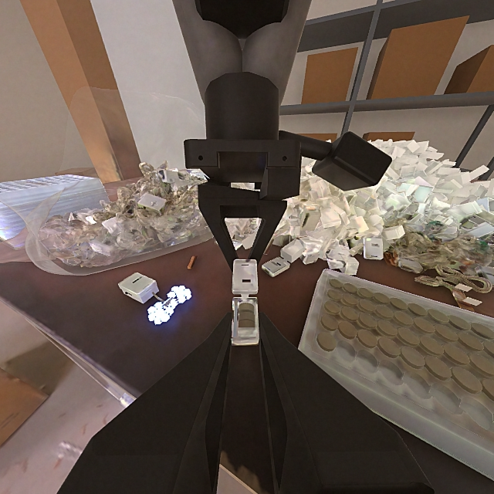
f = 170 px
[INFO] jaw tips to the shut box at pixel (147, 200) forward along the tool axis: 12.1 cm
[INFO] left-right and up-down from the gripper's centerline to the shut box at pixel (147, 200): 11.7 cm to the left / 6.8 cm up
